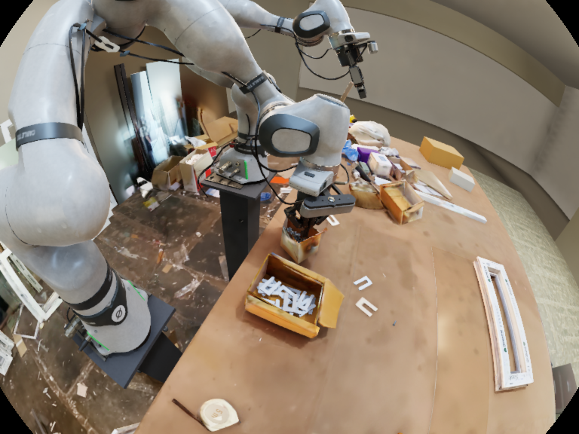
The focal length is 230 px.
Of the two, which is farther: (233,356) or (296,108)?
(233,356)

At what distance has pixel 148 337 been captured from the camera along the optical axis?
15.26 inches

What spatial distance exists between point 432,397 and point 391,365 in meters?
0.146

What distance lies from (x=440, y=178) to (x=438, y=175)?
27mm

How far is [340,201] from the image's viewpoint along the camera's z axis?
0.465 m

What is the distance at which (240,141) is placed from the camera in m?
0.778

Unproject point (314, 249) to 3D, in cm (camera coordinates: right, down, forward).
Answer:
(7.3, 9.5, 66.0)

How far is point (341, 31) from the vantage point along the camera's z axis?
510 millimetres

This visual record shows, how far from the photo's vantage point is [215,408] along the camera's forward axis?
303 millimetres

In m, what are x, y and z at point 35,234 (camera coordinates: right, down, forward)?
(-0.272, 0.019, 0.138)

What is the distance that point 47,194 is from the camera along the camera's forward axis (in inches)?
5.27

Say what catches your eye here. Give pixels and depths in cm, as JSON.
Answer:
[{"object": "white tape measure", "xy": [220, 415], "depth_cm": 29.4}]

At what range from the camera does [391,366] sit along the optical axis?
422mm

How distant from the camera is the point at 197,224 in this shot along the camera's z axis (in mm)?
1788

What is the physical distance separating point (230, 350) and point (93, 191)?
407 mm

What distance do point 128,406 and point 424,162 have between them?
92.75 inches

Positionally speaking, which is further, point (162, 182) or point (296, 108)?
point (162, 182)

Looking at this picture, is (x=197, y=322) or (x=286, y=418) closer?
(x=286, y=418)
